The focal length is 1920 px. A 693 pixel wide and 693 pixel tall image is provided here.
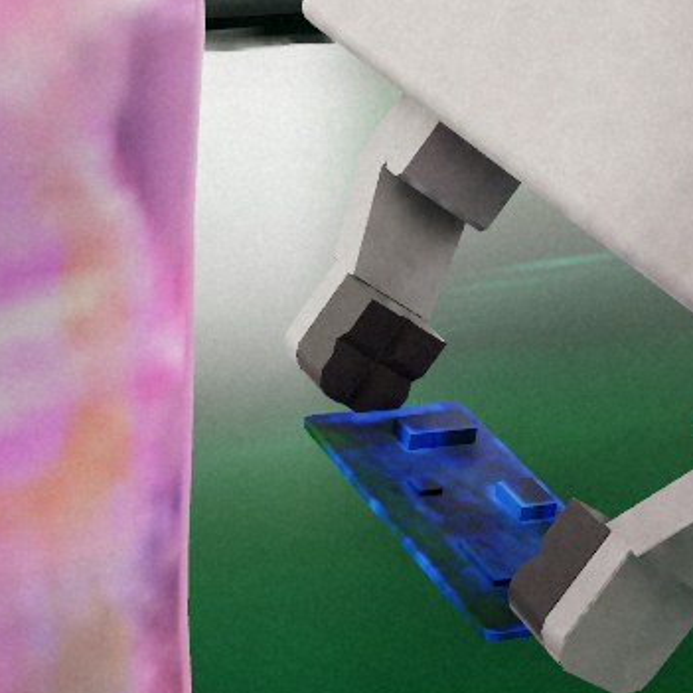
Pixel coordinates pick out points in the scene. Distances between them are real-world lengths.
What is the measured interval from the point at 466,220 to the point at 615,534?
89 mm

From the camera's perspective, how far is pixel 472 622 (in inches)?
10.27

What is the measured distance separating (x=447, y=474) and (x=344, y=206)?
0.21 meters

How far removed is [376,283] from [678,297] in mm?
78

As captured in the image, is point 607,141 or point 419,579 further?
point 419,579

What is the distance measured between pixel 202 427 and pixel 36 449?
234 millimetres

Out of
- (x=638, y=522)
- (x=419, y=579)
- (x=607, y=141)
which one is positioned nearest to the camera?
(x=638, y=522)

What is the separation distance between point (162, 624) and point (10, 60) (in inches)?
2.23

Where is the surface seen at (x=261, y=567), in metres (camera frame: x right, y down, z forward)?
(-0.015, 0.040, 0.345)

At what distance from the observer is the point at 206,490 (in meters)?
0.37

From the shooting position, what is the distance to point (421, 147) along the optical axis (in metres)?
0.31

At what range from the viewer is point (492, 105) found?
287mm

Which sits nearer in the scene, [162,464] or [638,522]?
[162,464]

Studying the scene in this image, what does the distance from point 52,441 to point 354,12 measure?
183 mm

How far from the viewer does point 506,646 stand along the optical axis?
0.33m

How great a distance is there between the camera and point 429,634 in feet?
1.07

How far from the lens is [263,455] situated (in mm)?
381

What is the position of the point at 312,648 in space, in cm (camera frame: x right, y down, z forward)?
(-0.6, 5.1, 32.3)

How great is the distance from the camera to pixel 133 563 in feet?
0.54

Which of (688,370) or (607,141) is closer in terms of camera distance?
(607,141)

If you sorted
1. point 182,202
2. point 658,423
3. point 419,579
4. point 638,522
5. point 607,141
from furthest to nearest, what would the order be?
point 658,423
point 419,579
point 607,141
point 638,522
point 182,202

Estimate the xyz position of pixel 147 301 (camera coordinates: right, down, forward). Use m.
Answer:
(-0.016, -0.004, 0.155)

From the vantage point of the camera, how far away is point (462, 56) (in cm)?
29.7
